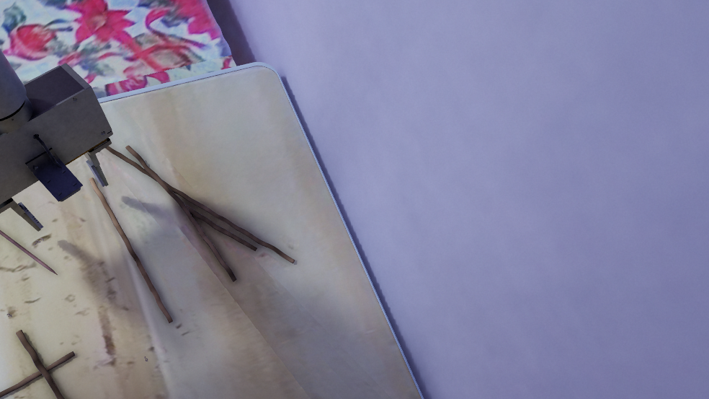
Straight-line distance, the loose stick at pixel 169,319 to point 406,280: 281 millimeters.
Straight-line distance, point 608,251 to point 403,286: 320 millimeters.
Straight-line distance, point 665,161 to point 437,225: 246 millimeters.
Straight-line distance, point 438,317 to point 406,314: 85 millimeters.
The range from the camera to point 438,317 is 539 millimeters.
The loose stick at pixel 169,319 appears at a camera distance of 584 millimeters.
Along the optical axis, point 608,251 is offset behind point 665,161 by 50 millimeters.
From the lens, point 403,286 is about 599 millimeters away.
